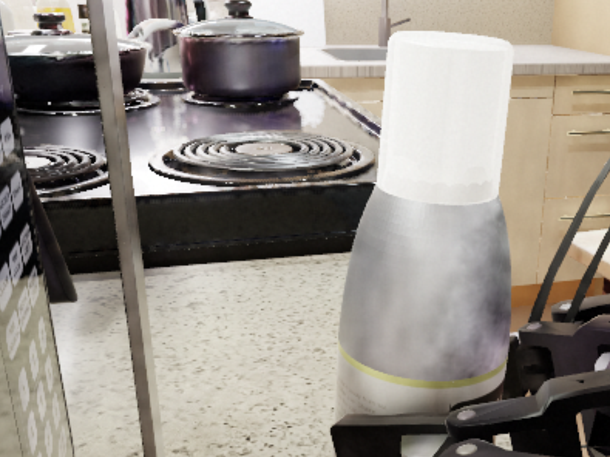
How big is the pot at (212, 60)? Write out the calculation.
True size ≈ 18.0 cm
Opposite edges: (180, 65), (301, 66)
Apparent size = √((301 - 180)² + (66 - 65)²) = 121 px
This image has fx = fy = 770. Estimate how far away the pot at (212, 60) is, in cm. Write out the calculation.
Distance from the camera = focal length × true size / apparent size = 770 × 18.0 / 121 = 114.5 cm
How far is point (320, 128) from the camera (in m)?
0.989
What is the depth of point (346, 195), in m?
0.687
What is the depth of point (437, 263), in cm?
20.5
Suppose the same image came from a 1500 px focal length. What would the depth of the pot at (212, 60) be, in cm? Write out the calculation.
Distance from the camera = focal length × true size / apparent size = 1500 × 18.0 / 121 = 223.1 cm
